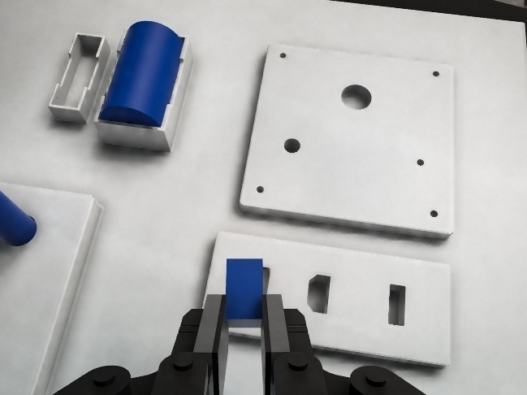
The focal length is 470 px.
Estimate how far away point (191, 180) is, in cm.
25.5
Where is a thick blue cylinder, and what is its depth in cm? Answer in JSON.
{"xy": [131, 80], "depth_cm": 23.9}
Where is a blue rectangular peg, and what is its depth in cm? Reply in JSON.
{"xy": [244, 298], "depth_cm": 15.5}
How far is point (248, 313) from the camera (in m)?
0.154
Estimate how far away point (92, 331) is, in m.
0.225
